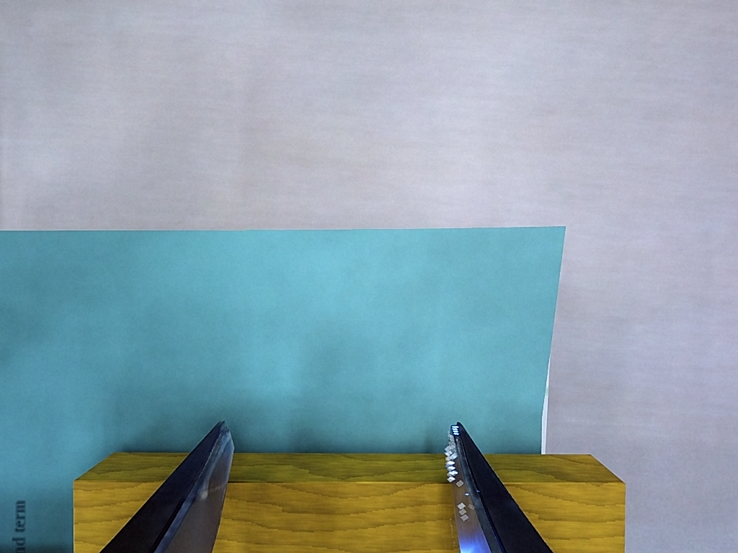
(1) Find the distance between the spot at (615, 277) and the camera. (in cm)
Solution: 20.9
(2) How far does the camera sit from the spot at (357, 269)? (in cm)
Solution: 10.9
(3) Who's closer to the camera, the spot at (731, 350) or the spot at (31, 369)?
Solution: spot at (31, 369)
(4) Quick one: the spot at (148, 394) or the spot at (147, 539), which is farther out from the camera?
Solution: spot at (148, 394)
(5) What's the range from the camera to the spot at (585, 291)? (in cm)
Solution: 21.0
